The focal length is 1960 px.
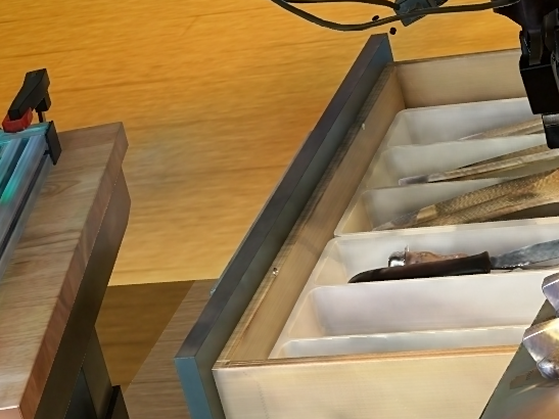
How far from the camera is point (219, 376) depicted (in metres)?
1.605

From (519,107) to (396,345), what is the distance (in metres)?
0.473

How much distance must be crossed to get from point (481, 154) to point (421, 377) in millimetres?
485

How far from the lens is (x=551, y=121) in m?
1.636

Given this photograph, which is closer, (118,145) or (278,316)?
(278,316)

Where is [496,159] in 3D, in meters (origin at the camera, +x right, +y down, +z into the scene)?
(0.217, -0.050, 1.965)

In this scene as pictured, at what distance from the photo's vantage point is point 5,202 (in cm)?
194.6

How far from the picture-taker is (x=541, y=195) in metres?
1.836

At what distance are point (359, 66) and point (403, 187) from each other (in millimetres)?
188

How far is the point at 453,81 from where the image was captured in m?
2.099

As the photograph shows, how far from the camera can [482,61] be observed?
2.078 meters

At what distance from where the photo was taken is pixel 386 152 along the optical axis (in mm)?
2014

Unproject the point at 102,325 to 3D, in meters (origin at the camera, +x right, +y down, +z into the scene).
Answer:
(-0.323, 0.212, 3.577)

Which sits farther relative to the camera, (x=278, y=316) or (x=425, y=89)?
(x=425, y=89)

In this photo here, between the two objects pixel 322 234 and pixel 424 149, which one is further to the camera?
pixel 424 149

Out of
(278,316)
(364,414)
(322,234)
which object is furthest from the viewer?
(322,234)

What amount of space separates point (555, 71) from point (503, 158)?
37.3cm

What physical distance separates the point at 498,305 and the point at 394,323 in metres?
0.098

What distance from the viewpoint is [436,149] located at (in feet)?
6.558

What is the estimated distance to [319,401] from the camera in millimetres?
1588

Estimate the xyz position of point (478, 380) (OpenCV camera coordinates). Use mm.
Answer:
(156, 134, 1535)

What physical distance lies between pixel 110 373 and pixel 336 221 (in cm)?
158.1

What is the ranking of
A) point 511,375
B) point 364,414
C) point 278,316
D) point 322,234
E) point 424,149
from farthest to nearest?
point 424,149, point 322,234, point 278,316, point 364,414, point 511,375
